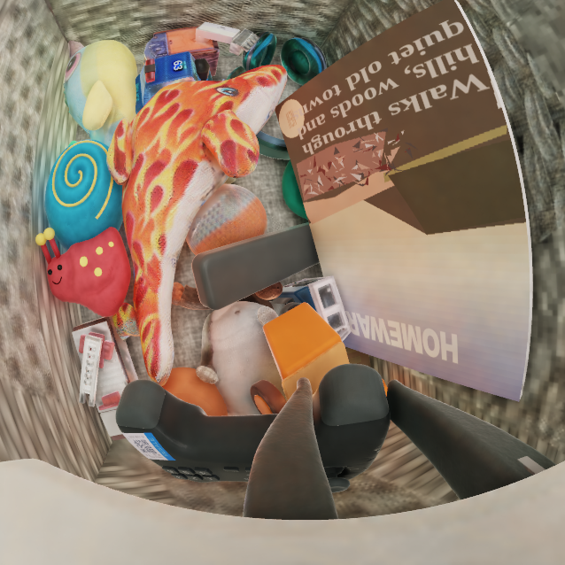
depth from camera for the magazine at pixel (381, 149)
a) 32.4 centimeters
b) 18.5 centimeters
Answer: b) 18.5 centimeters
Depth order question: does the flame patterned plush toy at pixel (174, 174) come after pixel (439, 429) going away from the camera?
a) Yes
b) No
Answer: a) Yes
Is it the case that the dark grey rectangular box at pixel (271, 259) lies farther from the camera than pixel (160, 120)?
a) No
b) Yes
Answer: b) Yes
Say whether pixel (134, 131) is located less than 44 centimeters from the camera that shot this.
a) No
b) Yes
Answer: b) Yes
Estimate the true distance between the magazine at pixel (381, 149) and the flame patterned plush toy at pixel (174, 174).
a) 15.3 centimeters
b) 46.6 centimeters
c) 26.7 centimeters
Answer: a) 15.3 centimeters
How far does pixel (382, 455) lie from the point of view of this shot?
a) 10.4 centimeters
b) 20.5 centimeters
Answer: b) 20.5 centimeters
What's the range from the camera to pixel (246, 141)?
a) 8.5 centimeters
b) 19.1 centimeters
c) 12.7 centimeters
d) 28.6 centimeters
Answer: b) 19.1 centimeters
Please tell me the depth of pixel (56, 106) as seen from the camera.
a) 19.9 centimeters
b) 11.2 centimeters
Answer: a) 19.9 centimeters
